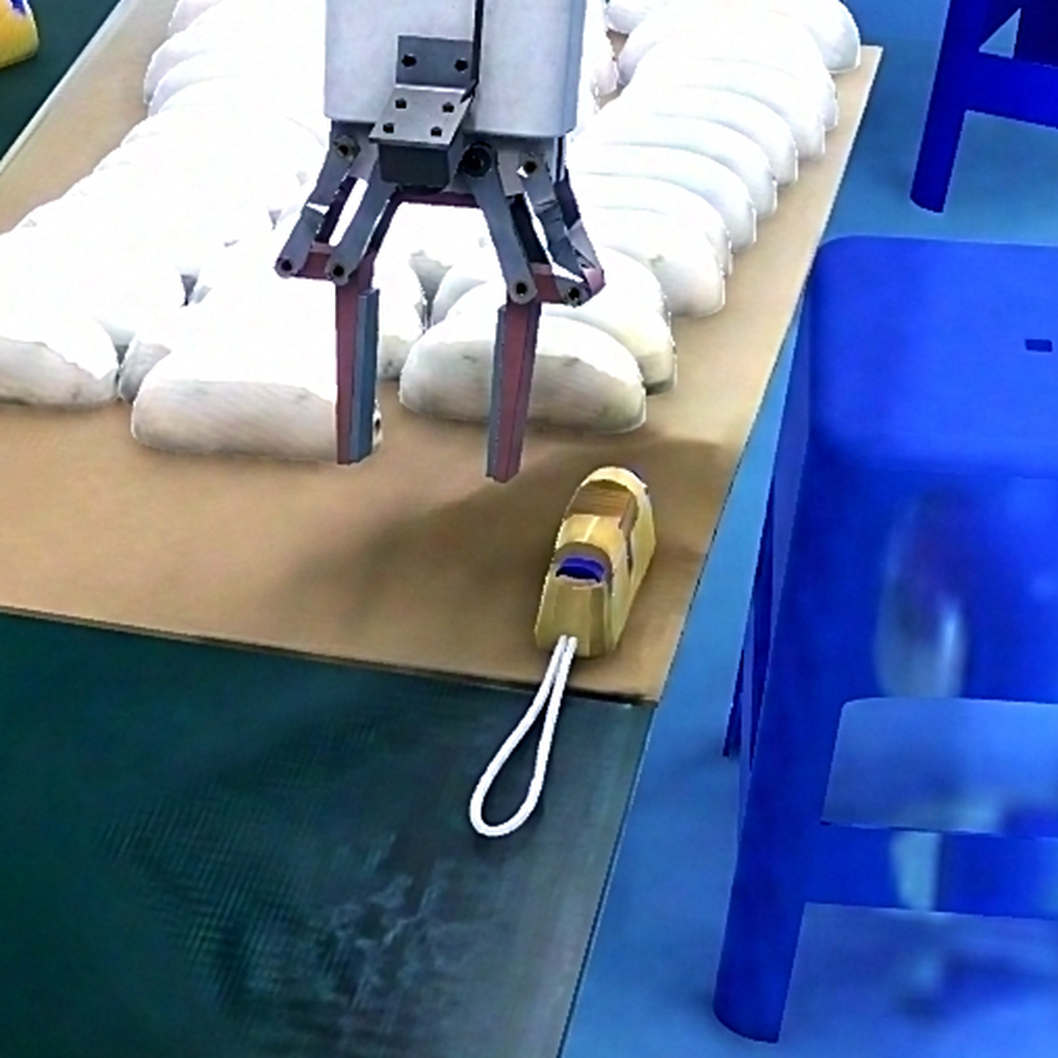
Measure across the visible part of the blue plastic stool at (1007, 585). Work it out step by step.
Physical size ≈ 43.5 cm
Edge pixels: (991, 916), (1025, 244)
Size in pixels = √((1025 - 991)² + (916 - 244)²) = 673 px
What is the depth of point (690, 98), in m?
1.63
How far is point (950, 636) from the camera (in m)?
2.16
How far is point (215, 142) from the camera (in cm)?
158.0
